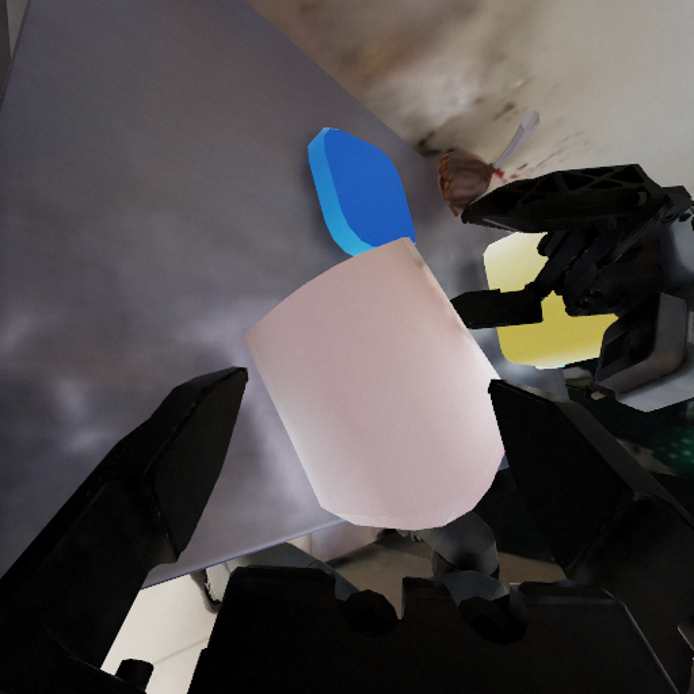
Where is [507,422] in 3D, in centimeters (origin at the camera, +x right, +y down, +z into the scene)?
(4.8, 2.2, 9.5)

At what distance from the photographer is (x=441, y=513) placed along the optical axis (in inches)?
5.04

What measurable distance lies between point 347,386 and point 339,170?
21.0cm

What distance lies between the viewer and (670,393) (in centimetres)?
15.0

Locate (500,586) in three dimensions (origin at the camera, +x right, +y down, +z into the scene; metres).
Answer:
(0.199, 0.310, 0.412)

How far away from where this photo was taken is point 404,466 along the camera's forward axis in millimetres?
127

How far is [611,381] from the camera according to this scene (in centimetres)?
16.7

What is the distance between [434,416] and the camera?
129mm

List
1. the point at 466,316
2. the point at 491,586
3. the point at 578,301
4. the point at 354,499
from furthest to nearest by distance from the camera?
1. the point at 491,586
2. the point at 466,316
3. the point at 578,301
4. the point at 354,499

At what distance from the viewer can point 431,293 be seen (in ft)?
0.519

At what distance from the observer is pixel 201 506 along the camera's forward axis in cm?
7.8

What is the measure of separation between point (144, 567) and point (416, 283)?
13.8 centimetres

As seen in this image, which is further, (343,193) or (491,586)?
(491,586)

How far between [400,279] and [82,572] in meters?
0.134

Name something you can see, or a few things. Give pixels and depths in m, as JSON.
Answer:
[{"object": "knotted bag", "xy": [471, 172], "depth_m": 0.372}, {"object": "pale pink food box", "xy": [403, 373], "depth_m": 0.129}]

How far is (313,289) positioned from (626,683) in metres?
0.120

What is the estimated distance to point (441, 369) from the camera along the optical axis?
14.0 centimetres

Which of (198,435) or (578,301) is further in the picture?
(578,301)
